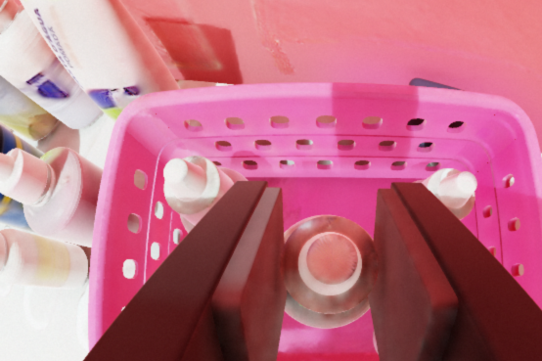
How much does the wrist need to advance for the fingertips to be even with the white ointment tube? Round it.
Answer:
approx. 0.02 meters
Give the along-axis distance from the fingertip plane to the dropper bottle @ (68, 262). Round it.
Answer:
approx. 0.04 meters
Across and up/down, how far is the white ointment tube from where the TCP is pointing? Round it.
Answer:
left by 0.07 meters, up by 0.06 meters
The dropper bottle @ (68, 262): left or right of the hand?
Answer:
left
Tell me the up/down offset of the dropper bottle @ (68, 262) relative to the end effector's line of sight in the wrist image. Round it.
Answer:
down by 0.04 meters
